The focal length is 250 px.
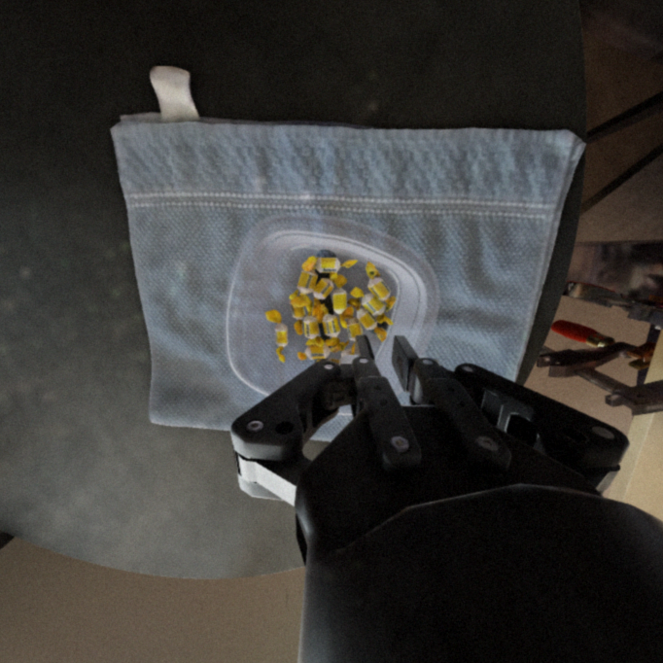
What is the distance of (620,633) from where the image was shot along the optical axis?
0.077ft

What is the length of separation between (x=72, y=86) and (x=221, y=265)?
200 mm

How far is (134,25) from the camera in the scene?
0.207 meters

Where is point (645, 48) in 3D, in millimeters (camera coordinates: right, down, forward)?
(536, -481, 408)

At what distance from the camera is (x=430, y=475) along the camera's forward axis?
6.8 centimetres

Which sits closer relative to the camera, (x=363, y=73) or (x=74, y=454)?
(x=363, y=73)

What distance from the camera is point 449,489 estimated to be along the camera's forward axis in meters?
0.065

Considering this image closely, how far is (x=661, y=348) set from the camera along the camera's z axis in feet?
0.945

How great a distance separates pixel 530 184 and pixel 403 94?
0.438 ft

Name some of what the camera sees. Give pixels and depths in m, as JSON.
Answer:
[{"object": "sweet", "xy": [330, 263], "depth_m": 0.233}]

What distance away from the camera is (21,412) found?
360mm

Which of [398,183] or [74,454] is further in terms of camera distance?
[74,454]

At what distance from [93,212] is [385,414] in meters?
0.355

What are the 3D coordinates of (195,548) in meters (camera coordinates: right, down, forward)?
(-0.229, 0.369, 0.429)

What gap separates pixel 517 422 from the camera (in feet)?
0.360

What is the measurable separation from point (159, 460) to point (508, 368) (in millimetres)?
480

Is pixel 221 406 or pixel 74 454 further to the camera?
pixel 74 454

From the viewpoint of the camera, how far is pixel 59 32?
0.699ft
